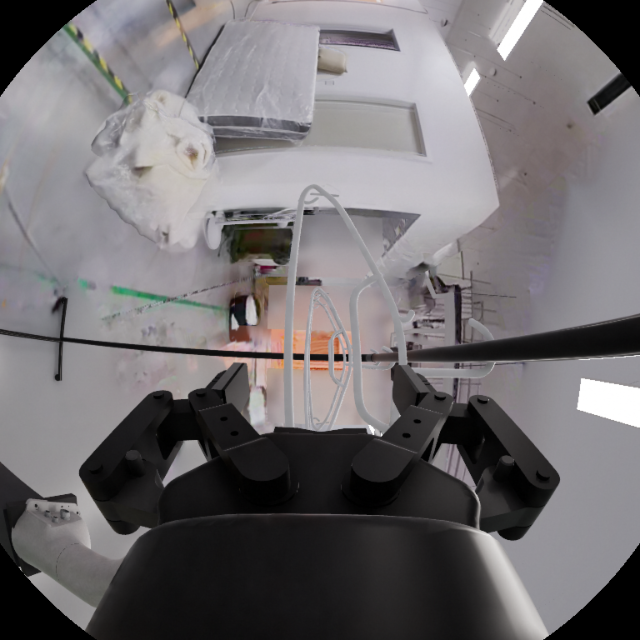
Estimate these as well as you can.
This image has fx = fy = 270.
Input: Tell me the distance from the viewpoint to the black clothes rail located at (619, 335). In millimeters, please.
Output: 74
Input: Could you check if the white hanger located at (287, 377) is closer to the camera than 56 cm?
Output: yes
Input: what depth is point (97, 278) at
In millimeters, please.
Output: 1162
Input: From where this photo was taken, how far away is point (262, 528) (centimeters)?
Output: 2.2
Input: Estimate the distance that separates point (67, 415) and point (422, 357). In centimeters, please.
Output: 159.1
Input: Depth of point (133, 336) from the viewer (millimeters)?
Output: 1541
